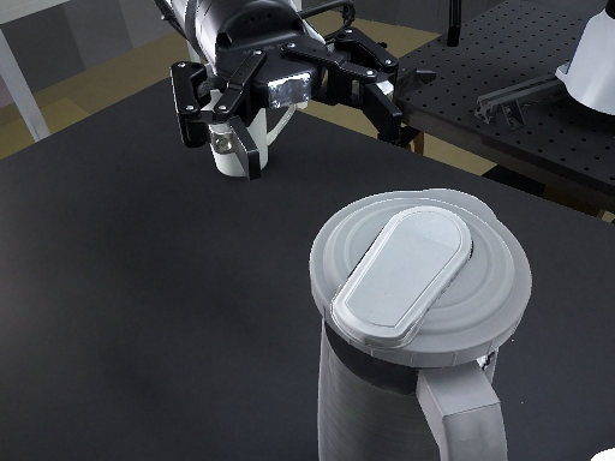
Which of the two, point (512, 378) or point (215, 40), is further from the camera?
point (512, 378)

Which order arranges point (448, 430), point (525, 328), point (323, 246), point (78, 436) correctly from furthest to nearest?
1. point (525, 328)
2. point (78, 436)
3. point (323, 246)
4. point (448, 430)

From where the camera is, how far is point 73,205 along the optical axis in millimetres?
618

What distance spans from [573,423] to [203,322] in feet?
1.061

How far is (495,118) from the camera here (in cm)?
68.9

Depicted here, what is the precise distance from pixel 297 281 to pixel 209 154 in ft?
0.886

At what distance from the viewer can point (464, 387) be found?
177mm

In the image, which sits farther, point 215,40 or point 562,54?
point 562,54

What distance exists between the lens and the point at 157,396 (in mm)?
419

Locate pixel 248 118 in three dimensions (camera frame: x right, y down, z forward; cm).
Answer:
(-3.9, -7.4, 32.6)

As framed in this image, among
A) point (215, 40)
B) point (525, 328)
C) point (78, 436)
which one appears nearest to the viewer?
point (215, 40)

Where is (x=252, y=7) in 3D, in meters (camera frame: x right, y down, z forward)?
(-0.037, -0.151, 0.335)

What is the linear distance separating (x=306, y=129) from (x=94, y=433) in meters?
0.477

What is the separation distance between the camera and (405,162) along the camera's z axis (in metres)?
0.642

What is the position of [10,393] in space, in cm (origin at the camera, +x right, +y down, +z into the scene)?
(-25.8, 14.1, 43.0)

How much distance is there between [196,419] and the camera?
0.402 metres

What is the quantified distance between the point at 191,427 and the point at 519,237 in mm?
378

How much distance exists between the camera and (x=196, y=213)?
1.947ft

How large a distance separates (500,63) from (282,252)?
1.791 ft

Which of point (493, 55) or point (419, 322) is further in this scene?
point (493, 55)

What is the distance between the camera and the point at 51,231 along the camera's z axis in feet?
1.922

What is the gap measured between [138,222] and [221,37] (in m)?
0.300

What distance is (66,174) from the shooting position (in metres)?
0.670
